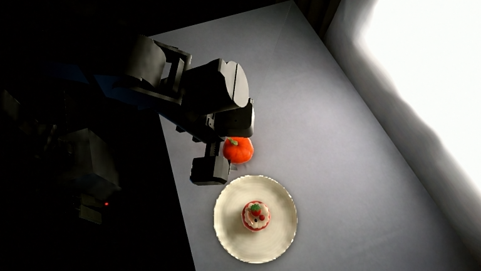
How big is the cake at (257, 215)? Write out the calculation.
Physical size ≈ 6.5 cm
Opposite edges: (241, 218), (269, 214)
Apparent size = sqrt((269 - 241)^2 + (218 - 214)^2) = 28 px
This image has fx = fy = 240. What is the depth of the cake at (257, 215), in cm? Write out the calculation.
Distance from the camera = focal length * physical size / apparent size = 240 * 6.5 / 28 = 55.7 cm
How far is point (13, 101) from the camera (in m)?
0.411
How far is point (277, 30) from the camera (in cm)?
85.9
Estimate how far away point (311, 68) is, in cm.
78.8
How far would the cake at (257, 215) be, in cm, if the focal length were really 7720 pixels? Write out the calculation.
Distance from the camera = focal length * physical size / apparent size = 7720 * 6.5 / 28 = 1792.1 cm
